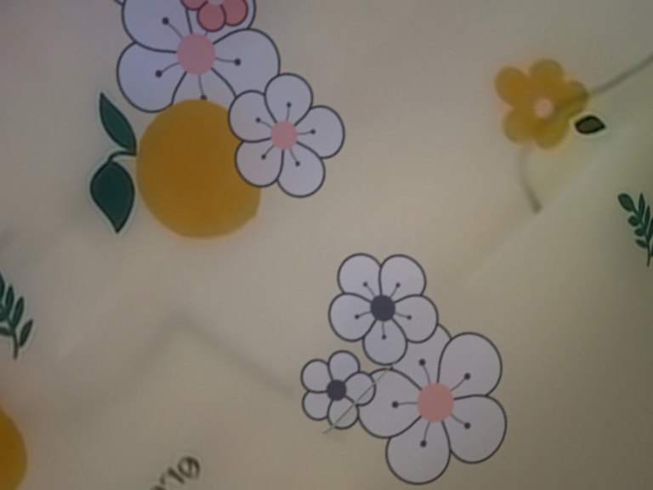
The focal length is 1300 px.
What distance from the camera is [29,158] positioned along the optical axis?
33.14 inches

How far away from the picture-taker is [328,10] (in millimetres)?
920

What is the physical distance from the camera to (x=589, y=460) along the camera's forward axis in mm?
998

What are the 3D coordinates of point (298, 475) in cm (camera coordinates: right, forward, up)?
(-2.0, 91.5, -16.2)

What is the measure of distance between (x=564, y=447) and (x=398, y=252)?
0.20m

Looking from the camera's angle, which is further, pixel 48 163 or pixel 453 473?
pixel 453 473

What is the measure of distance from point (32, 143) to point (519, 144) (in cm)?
35.6

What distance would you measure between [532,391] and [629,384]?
0.09m

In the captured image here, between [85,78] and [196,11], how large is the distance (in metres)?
0.09

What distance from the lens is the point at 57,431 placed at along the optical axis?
0.86 meters

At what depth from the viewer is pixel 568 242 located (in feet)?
3.20

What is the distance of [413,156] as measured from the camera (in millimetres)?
945

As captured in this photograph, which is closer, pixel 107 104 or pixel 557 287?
pixel 107 104

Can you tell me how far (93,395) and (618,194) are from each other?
1.384ft

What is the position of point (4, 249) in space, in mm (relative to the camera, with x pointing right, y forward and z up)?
(-208, 841, -3)

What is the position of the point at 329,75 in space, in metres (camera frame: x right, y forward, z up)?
(0.002, 0.926, 0.121)

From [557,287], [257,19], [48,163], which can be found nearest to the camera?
[48,163]

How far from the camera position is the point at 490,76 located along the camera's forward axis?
37.83 inches

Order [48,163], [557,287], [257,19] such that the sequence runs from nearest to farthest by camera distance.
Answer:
[48,163], [257,19], [557,287]

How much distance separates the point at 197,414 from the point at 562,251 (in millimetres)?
299

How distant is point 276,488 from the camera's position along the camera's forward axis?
2.989 feet

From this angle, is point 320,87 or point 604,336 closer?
point 320,87

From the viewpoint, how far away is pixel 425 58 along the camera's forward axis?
37.27 inches
